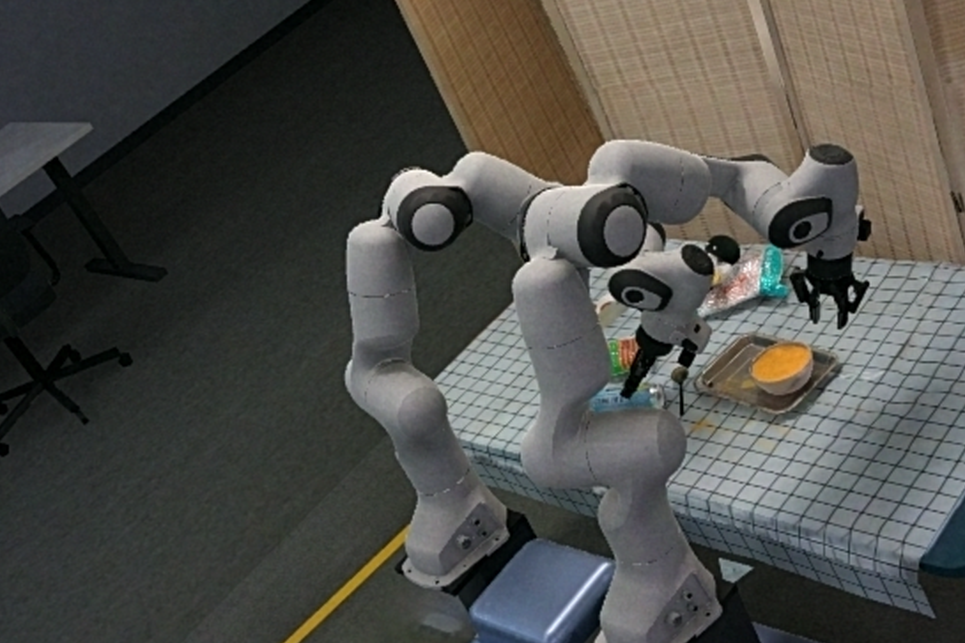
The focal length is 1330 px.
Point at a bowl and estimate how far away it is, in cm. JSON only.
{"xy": [772, 372], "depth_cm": 244.4}
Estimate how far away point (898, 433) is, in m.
2.263
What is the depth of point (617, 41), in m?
2.894
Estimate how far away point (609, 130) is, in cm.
306.5
